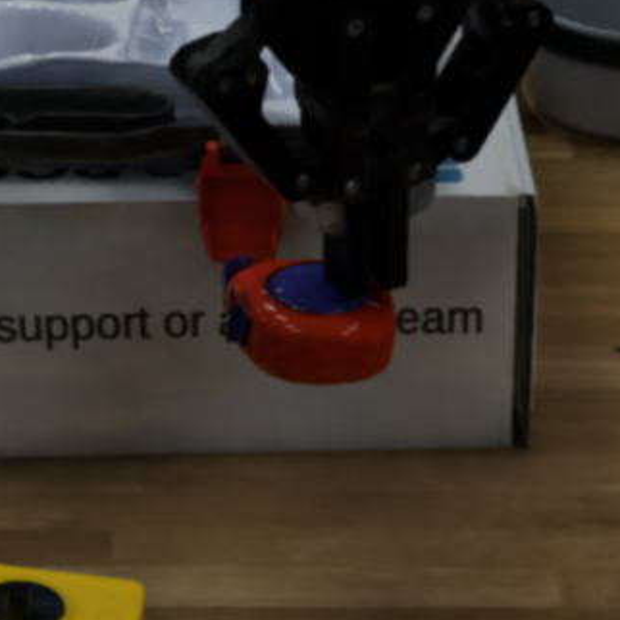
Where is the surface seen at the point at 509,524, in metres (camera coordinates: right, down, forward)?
(0.076, 0.082, 1.147)

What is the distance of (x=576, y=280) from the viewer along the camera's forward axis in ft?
4.35

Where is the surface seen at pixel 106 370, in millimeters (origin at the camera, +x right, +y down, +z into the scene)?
(-80, 24, 1174)

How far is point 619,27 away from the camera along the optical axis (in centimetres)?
153.5

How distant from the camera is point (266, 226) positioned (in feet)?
3.63

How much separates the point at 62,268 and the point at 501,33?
0.793 feet

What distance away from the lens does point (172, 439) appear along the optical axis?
1.19 metres

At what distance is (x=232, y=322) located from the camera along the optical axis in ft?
3.35

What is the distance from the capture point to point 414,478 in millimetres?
1178

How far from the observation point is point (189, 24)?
117.8cm

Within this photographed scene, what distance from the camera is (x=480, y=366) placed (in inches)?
46.41

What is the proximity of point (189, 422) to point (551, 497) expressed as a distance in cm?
14.6

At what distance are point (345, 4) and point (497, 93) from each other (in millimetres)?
69

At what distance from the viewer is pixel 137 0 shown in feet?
3.91

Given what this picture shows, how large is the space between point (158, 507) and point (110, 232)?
10.9 centimetres

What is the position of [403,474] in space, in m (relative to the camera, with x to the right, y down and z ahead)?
(0.037, 0.065, 1.180)
